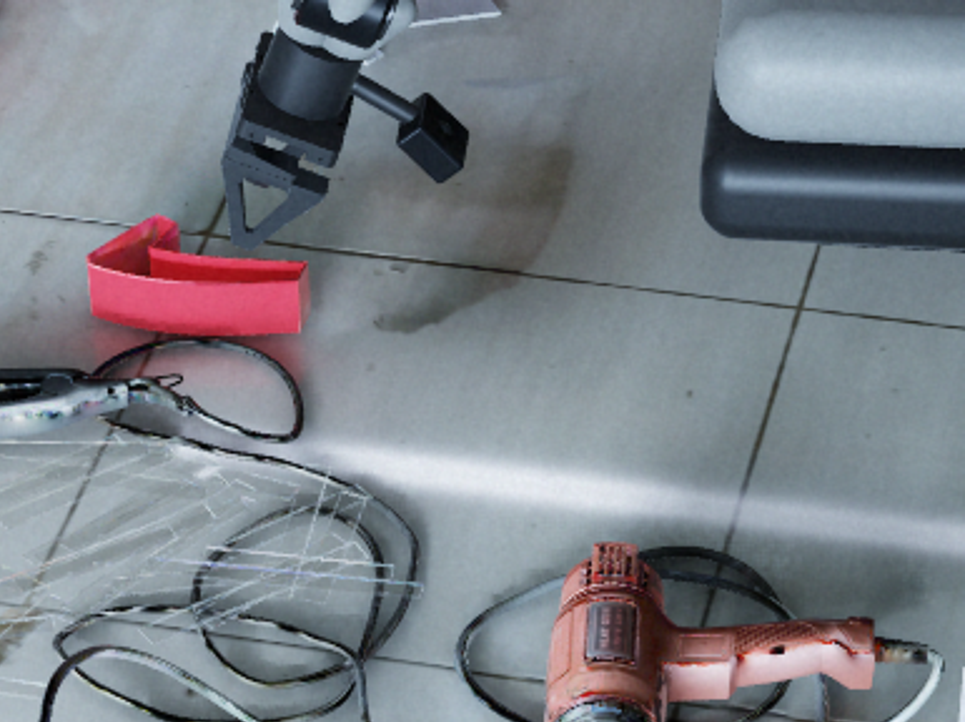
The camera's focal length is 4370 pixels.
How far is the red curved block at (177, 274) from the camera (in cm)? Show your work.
True size ≈ 14.6 cm
Edge pixels: (88, 262), (310, 294)
Size in the image = √((310 − 88)² + (294 − 262)²) = 224 px
Depth = focal length × true size ÷ size in the image = 4370 × 14.6 ÷ 224 = 284.8 cm
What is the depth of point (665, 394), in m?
2.733
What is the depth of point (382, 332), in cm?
280.2
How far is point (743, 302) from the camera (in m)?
2.806
